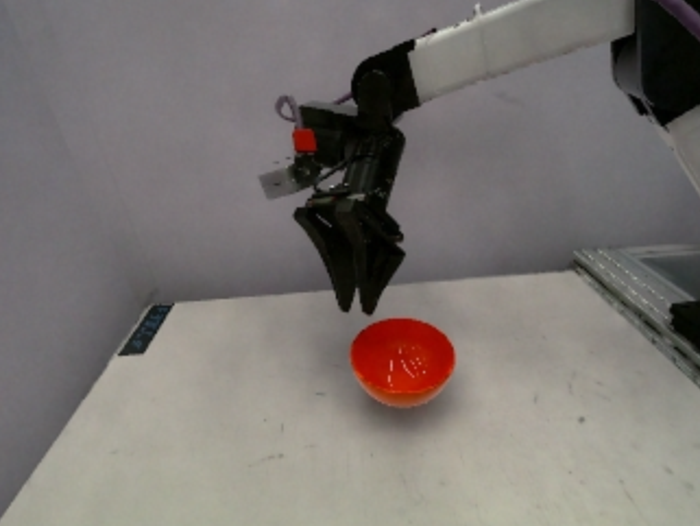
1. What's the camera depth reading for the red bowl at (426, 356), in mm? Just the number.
431
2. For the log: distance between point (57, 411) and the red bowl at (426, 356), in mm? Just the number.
447
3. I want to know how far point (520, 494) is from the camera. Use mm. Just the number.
317
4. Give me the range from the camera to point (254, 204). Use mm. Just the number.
587
